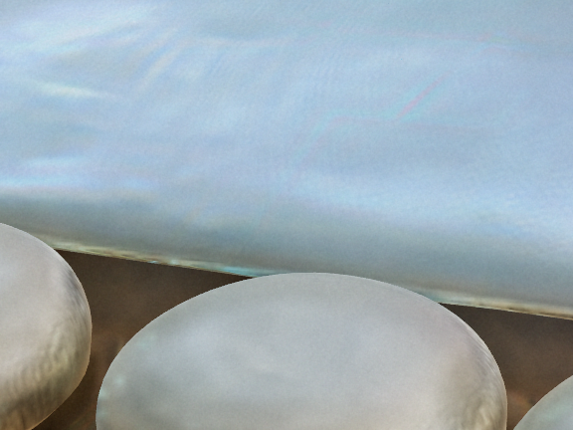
estimated depth of the spot at [450, 216] - 792 mm
camera range to the spot at [155, 50] - 886 mm
lens-to-spot at [461, 235] distance - 787 mm
measured depth of the spot at [513, 123] - 809 mm
the spot at [205, 424] depth from viewpoint - 717 mm
the spot at [155, 50] to the spot at [513, 123] dist - 125 mm
estimated depth of the spot at [311, 147] - 826 mm
measured depth of the spot at [102, 409] - 744 mm
